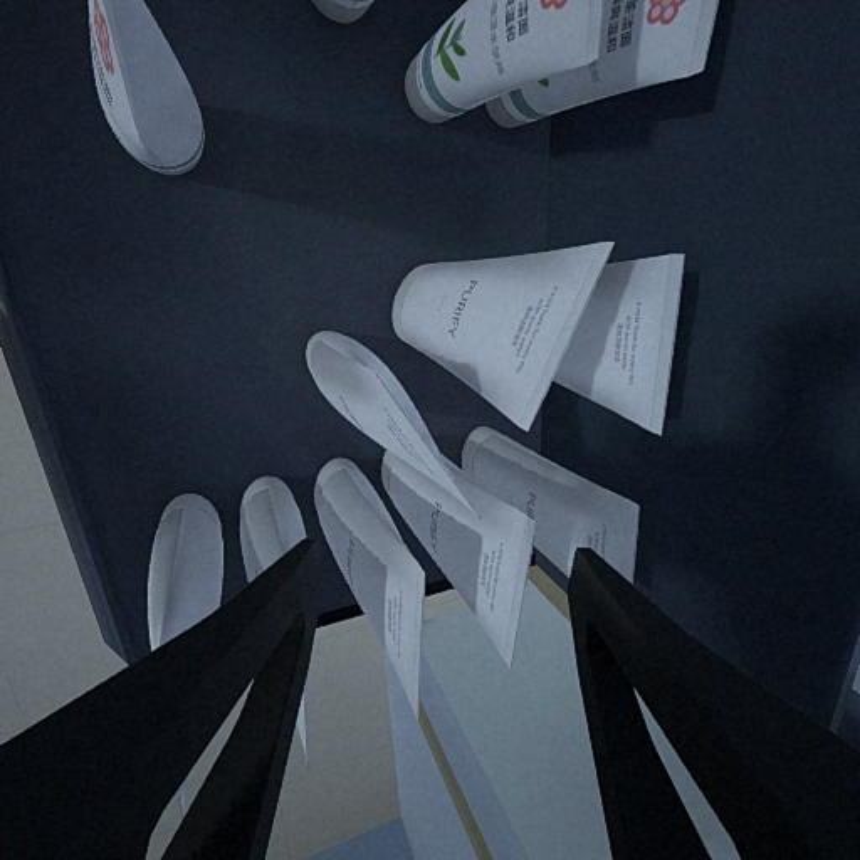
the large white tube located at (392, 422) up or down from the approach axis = Down
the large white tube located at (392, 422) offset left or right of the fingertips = Left: 22 millimeters
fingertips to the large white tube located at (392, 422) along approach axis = 92 millimeters
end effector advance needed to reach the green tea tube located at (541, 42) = 164 millimeters
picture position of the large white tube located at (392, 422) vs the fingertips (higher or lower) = Higher
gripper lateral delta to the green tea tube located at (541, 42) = Right: 34 millimeters
